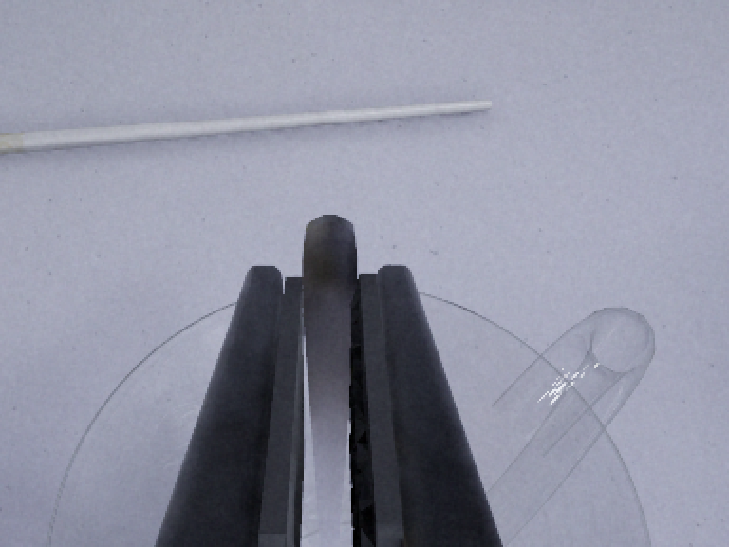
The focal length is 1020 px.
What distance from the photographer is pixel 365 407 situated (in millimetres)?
93

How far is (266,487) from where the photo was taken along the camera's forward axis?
0.080 metres

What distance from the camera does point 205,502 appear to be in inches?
2.98

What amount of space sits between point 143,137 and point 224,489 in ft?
0.854

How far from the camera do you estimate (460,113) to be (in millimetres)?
331

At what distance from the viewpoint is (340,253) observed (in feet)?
0.375

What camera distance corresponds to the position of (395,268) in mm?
118

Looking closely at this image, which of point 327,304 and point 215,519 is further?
point 327,304

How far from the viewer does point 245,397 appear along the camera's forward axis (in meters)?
0.090

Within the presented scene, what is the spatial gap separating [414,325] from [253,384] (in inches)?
0.78

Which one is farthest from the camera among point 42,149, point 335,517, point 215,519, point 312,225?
point 42,149

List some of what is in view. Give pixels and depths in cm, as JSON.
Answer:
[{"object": "white chopstick", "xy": [95, 137], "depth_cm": 32.2}]

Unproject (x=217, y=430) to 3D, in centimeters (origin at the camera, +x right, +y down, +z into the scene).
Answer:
(-1.2, 1.3, 8.5)

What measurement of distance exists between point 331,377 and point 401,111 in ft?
0.678

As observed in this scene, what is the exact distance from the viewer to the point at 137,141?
0.325 meters

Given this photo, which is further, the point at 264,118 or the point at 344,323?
the point at 264,118

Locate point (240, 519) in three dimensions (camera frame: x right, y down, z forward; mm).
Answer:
(-9, 18, 74)

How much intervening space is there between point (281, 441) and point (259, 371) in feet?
0.036
